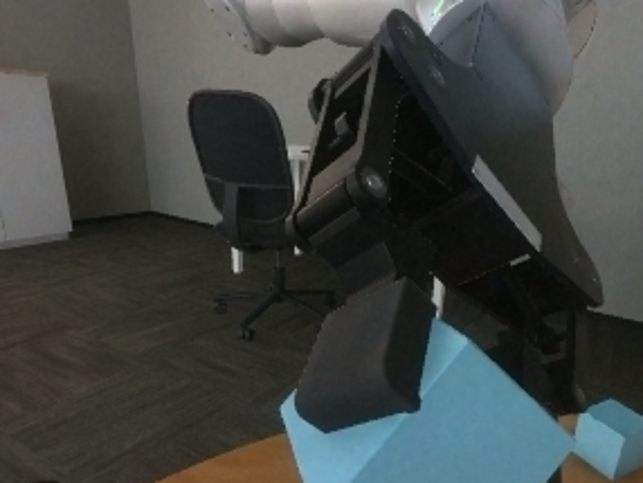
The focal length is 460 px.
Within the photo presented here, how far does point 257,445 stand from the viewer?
27.1cm

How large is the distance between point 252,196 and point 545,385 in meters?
1.97

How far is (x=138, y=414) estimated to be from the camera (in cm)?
158.9

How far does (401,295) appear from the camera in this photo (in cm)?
6.3

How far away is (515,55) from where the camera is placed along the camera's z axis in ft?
0.52

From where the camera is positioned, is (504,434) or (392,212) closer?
(504,434)

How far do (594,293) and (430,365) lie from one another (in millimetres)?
79

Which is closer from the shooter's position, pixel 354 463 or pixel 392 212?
pixel 354 463

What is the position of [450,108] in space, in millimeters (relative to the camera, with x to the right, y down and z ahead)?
(27, -27, 95)

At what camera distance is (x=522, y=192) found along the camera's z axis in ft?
0.34

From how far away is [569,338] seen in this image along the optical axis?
0.329 feet

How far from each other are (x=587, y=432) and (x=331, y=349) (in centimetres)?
25.4

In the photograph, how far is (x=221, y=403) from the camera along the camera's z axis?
163.9 centimetres

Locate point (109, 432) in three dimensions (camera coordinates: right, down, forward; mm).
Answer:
(-636, 596, 1501)

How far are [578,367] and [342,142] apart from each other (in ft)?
0.23

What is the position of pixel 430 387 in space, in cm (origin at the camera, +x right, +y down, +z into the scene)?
(1.4, 1.9, 5.6)

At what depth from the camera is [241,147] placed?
6.326 feet

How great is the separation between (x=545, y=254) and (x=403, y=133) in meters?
0.05

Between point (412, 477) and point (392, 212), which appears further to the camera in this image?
point (392, 212)

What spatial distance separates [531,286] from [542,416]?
63 millimetres

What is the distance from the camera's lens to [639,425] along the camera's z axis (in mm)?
229
